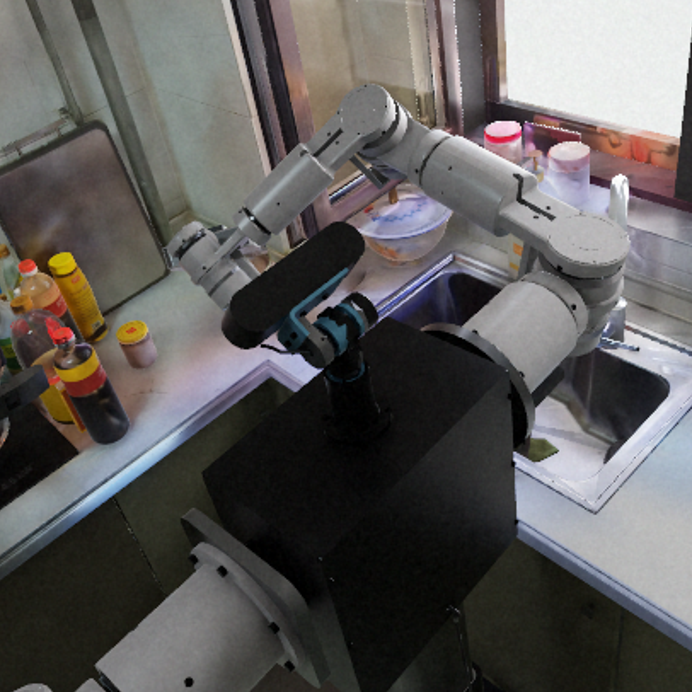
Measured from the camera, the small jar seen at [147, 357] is 5.6 feet away.
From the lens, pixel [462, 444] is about 2.7 feet away.
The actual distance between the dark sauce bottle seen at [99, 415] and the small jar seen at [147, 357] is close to 0.8 feet.
